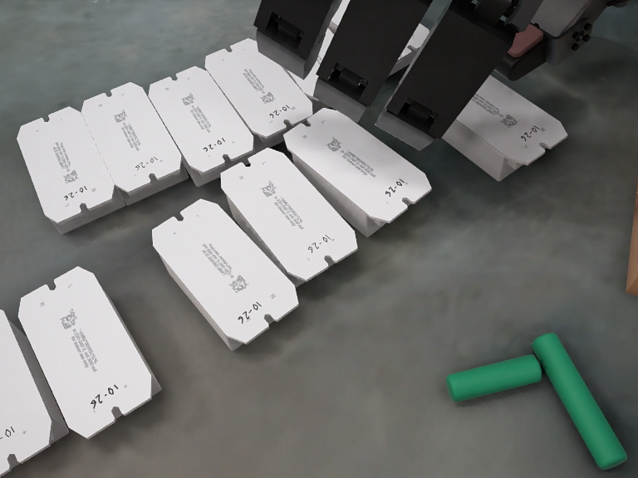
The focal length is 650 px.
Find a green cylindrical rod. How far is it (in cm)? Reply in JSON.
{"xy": [561, 372], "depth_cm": 27.9}
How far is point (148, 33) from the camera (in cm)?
46.2
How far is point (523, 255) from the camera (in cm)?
32.9
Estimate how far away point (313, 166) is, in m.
0.34
